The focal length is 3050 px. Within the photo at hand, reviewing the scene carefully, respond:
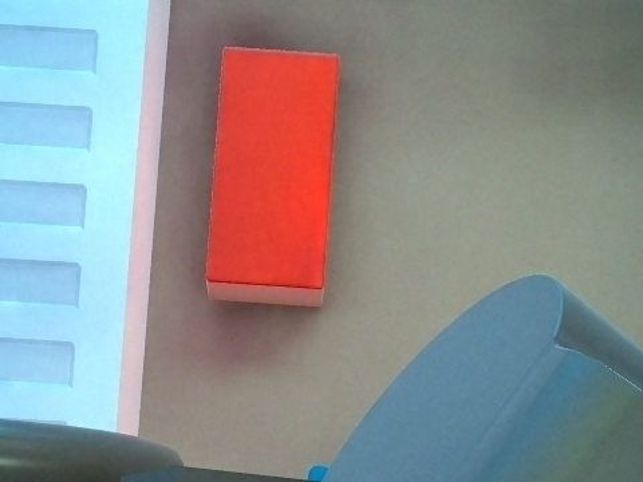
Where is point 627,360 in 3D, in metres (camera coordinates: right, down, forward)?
(0.042, 0.017, 0.424)

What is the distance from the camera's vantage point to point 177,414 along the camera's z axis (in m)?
0.784

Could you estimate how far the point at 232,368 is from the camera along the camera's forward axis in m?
0.786

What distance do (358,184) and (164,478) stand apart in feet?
1.077

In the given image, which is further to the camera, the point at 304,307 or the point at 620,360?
the point at 304,307

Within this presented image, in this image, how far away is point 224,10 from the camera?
802 mm

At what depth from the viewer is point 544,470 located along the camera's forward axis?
395 mm

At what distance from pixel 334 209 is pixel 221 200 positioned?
0.042 m

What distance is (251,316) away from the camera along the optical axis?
2.586 ft

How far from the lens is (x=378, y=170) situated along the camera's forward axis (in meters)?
0.795

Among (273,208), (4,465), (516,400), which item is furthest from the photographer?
(273,208)

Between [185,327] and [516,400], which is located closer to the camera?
[516,400]

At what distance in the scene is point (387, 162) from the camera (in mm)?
796

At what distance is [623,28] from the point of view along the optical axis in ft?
2.632

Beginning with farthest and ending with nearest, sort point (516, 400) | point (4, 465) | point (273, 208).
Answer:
point (273, 208), point (4, 465), point (516, 400)

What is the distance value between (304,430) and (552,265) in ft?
0.253

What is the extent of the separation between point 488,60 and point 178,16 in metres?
0.082

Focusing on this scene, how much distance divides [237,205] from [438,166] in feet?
0.204

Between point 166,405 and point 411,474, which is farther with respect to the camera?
point 166,405

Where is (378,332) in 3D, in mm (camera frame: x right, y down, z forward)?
(15, 24, 788)

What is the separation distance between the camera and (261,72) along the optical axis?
0.768 m

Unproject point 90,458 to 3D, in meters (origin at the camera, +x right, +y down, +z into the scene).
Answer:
(-0.044, 0.042, 0.586)

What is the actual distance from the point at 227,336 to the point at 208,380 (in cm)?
1.2
